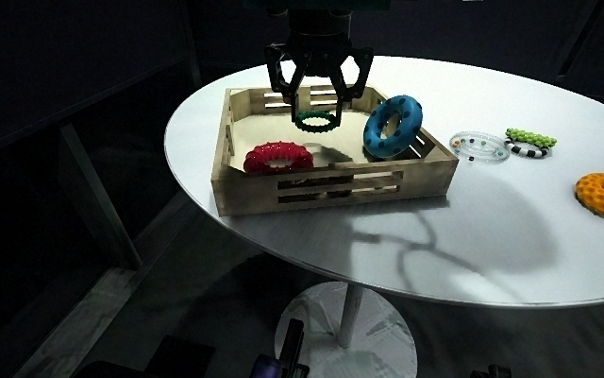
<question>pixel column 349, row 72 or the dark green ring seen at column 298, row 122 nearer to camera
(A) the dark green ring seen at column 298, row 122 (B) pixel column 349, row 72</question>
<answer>(A) the dark green ring seen at column 298, row 122</answer>
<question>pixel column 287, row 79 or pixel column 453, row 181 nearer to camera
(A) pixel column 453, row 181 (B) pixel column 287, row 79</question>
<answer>(A) pixel column 453, row 181</answer>
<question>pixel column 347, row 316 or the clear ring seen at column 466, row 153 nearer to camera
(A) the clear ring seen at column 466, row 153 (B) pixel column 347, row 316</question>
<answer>(A) the clear ring seen at column 466, row 153</answer>
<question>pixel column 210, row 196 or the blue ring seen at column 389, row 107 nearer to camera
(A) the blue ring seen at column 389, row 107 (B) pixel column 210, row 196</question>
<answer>(B) pixel column 210, row 196</answer>
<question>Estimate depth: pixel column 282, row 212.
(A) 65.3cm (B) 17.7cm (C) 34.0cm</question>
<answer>(C) 34.0cm</answer>
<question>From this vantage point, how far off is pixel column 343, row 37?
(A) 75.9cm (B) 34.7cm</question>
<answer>(B) 34.7cm</answer>
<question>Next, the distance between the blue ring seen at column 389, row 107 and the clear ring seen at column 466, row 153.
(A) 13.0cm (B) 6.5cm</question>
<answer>(A) 13.0cm</answer>
